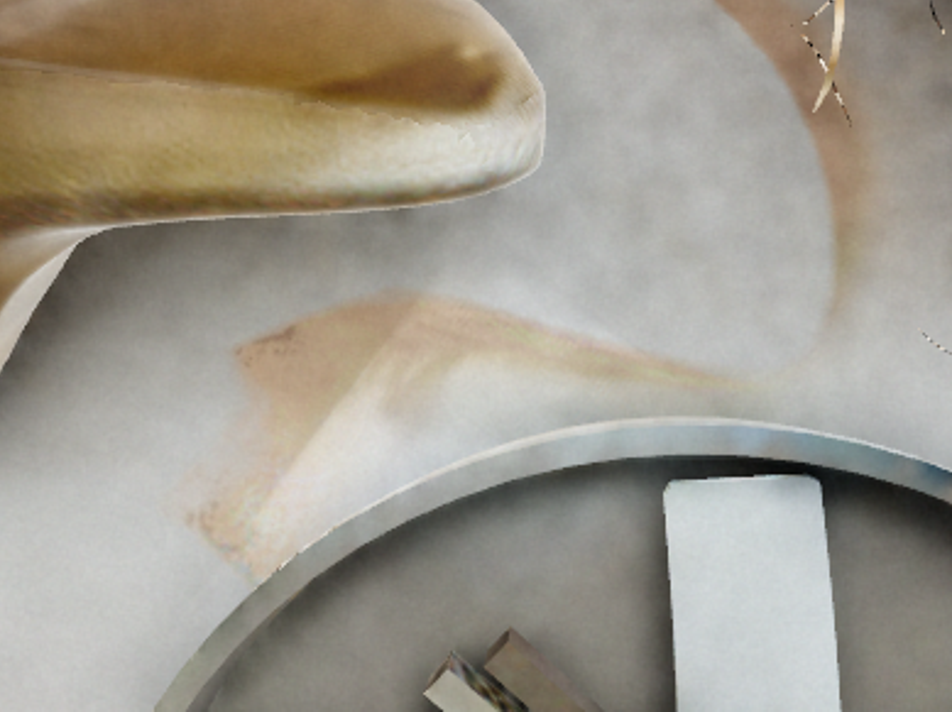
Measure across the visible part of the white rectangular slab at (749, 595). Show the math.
True size ≈ 3.0 cm
Edge pixels: (670, 600), (831, 591)
Size in the image = sqrt((831 - 670)^2 + (600 - 591)^2) = 161 px
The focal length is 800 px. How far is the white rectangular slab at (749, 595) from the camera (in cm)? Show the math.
Depth = focal length * true size / size in the image = 800 * 3.0 / 161 = 14.9 cm
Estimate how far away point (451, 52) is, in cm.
10.6
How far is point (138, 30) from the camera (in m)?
0.094
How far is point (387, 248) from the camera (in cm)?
16.3
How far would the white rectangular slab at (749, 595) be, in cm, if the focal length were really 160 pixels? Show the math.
Depth = focal length * true size / size in the image = 160 * 3.0 / 161 = 3.0 cm
